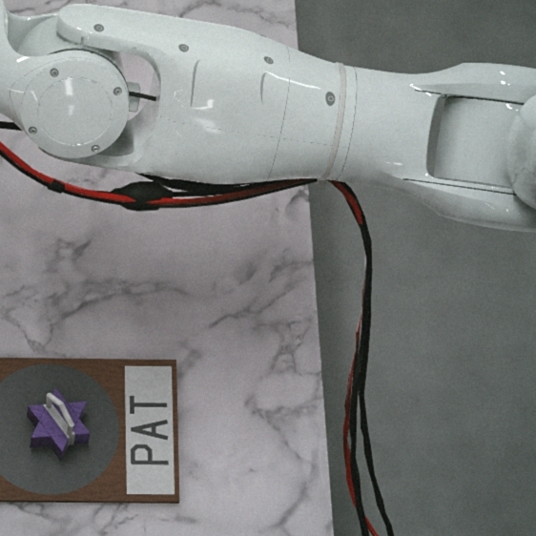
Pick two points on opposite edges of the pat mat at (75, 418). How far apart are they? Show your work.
True size ≈ 11.6 cm
Endpoints: (75, 502), (76, 358)
Size in the image = sqrt((76 - 75)^2 + (502 - 358)^2) = 144 px
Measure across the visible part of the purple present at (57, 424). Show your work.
True size ≈ 5.4 cm
Endpoints: (54, 389), (61, 460)
Size in the image = sqrt((61 - 54)^2 + (460 - 389)^2) = 71 px
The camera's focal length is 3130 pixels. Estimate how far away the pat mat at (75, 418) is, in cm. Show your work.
Depth = focal length * true size / size in the image = 3130 * 11.6 / 144 = 252.1 cm
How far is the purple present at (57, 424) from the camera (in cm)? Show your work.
Depth = focal length * true size / size in the image = 3130 * 5.4 / 71 = 238.1 cm
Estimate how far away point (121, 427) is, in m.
2.387
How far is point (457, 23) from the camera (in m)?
3.406
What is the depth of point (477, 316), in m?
3.267
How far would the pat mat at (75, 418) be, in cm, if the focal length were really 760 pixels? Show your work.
Depth = focal length * true size / size in the image = 760 * 11.6 / 144 = 61.2 cm
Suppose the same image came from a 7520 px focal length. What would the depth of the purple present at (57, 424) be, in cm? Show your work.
Depth = focal length * true size / size in the image = 7520 * 5.4 / 71 = 571.9 cm
